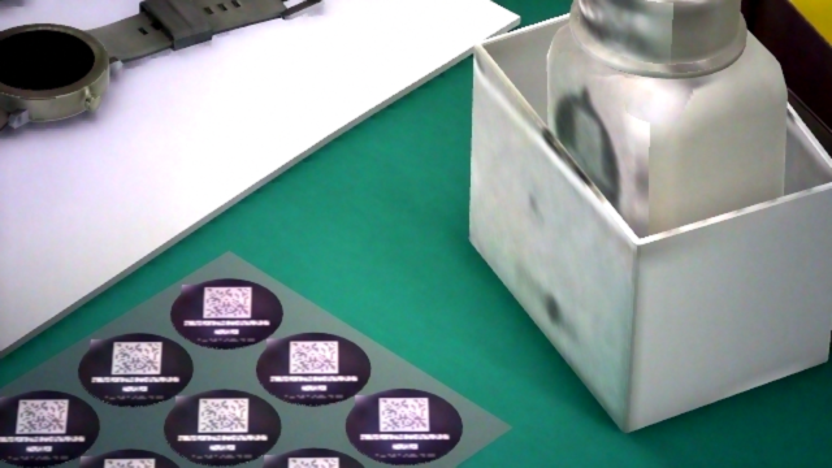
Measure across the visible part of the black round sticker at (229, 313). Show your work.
Real size ≈ 3.5 cm
Opposite edges: (170, 313), (283, 313)
Apparent size = 283 - 170 = 113 px
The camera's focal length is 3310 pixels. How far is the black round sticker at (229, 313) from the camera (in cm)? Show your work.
Depth = focal length * real size / apparent size = 3310 * 3.5 / 113 = 102.5 cm
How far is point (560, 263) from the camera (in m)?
1.01
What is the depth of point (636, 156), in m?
0.96
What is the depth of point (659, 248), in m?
0.96
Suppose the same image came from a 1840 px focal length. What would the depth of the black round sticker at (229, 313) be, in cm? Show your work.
Depth = focal length * real size / apparent size = 1840 * 3.5 / 113 = 57.0 cm
